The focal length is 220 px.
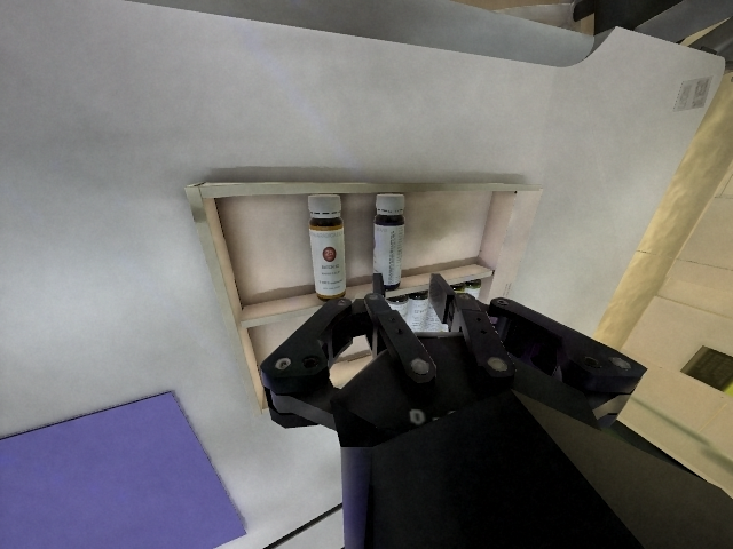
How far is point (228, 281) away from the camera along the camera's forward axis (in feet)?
0.46

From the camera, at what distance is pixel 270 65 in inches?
4.91

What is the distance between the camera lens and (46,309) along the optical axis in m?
0.13

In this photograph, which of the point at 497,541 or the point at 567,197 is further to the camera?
the point at 567,197

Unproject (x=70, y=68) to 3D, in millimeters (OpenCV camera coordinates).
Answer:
(-135, -94, 99)

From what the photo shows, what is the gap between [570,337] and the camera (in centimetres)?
9.1

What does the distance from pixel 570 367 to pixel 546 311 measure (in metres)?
0.38

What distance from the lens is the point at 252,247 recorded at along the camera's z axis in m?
0.15

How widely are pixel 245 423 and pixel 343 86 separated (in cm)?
29.8

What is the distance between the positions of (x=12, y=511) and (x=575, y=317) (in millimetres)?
737

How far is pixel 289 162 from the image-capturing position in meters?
0.15

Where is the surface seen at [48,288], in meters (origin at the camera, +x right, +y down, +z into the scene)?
(-0.181, 0.008, 0.124)

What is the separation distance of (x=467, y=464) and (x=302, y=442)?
0.30 meters

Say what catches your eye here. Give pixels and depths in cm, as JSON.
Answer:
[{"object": "white bottle", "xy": [325, 238], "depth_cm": 14.8}]

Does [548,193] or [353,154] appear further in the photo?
[548,193]

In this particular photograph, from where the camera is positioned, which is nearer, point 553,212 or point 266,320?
point 266,320

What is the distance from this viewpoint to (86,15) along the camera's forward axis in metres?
0.10

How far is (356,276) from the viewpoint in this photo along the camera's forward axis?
0.20 metres
